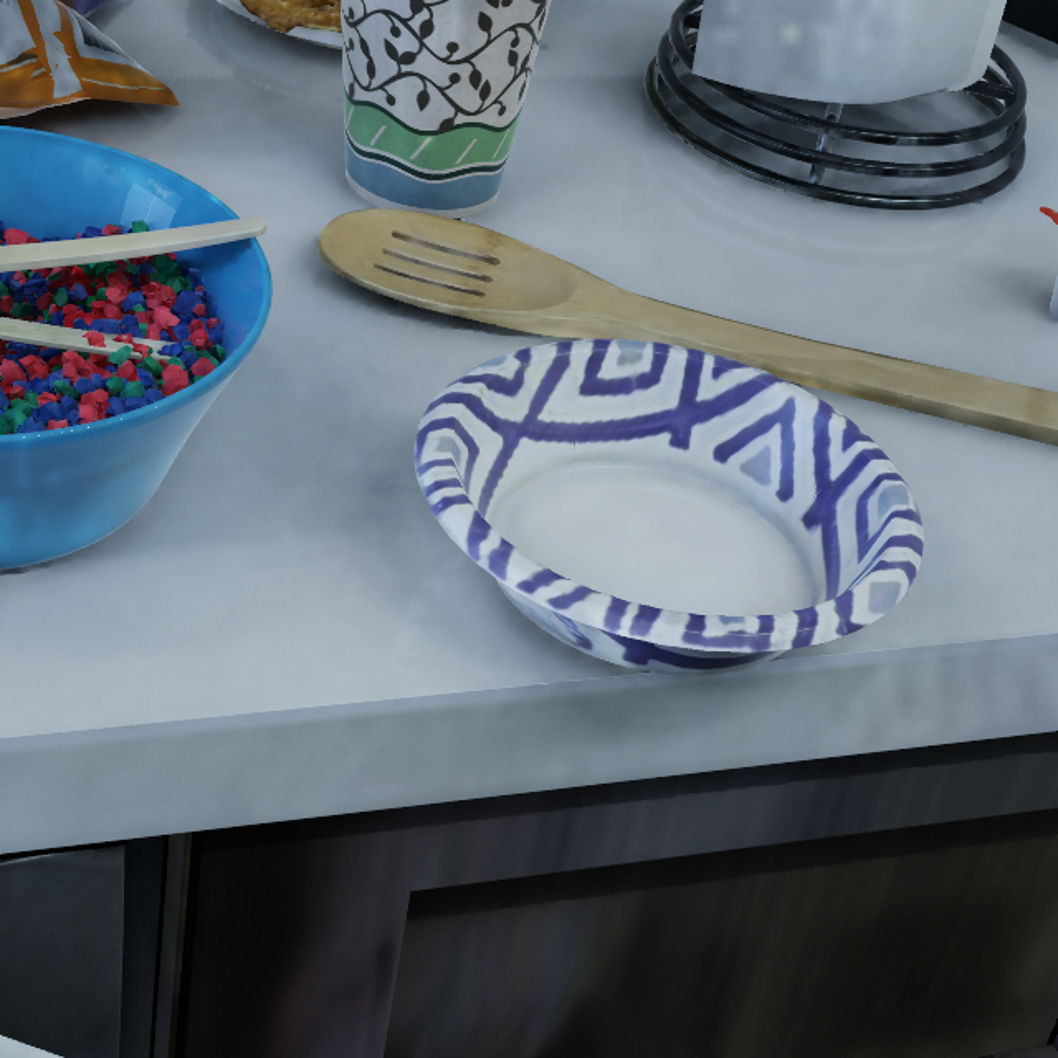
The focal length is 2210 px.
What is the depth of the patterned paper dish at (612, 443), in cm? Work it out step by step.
Real span ~ 15.0 cm
Opposite edges: (418, 426), (908, 590)
Span in pixels = sqrt((908 - 418)**2 + (590 - 426)**2) = 517 px
Depth = focal length * real span / span in pixels = 2210 * 15.0 / 517 = 64.1 cm
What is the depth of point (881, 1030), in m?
0.834
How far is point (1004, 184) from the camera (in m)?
0.917
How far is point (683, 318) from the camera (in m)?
0.784
